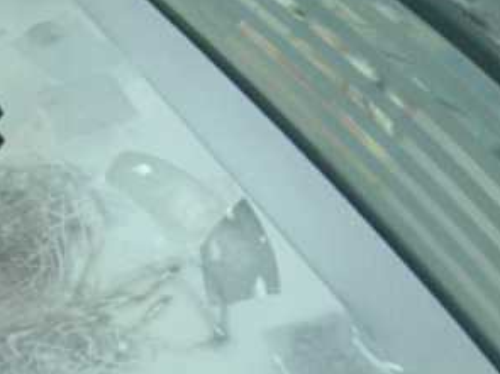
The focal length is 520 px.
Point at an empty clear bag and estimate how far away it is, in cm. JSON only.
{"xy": [104, 110], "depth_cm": 68.6}
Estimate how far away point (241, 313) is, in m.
0.538
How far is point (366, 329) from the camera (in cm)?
53.8
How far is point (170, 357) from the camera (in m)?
0.498
